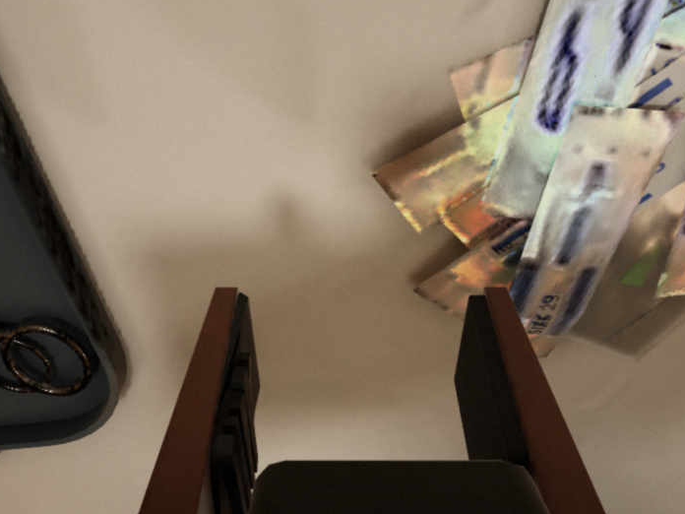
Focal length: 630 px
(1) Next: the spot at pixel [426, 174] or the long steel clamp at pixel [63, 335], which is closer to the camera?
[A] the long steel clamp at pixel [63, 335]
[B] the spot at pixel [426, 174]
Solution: B
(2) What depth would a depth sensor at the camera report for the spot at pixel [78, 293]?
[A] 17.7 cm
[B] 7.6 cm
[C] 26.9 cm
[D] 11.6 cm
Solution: A
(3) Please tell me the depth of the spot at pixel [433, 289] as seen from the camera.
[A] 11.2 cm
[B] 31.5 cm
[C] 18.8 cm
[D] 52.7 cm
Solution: C
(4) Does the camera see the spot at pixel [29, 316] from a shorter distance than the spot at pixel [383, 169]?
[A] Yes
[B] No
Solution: B
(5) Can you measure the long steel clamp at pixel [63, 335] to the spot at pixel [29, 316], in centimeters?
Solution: 1.4 cm
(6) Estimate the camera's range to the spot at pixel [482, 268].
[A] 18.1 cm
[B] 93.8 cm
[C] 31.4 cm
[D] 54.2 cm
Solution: A
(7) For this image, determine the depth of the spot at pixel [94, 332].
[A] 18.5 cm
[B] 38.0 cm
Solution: A
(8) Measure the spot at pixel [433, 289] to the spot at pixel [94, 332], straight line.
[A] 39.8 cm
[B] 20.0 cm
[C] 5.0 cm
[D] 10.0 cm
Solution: D
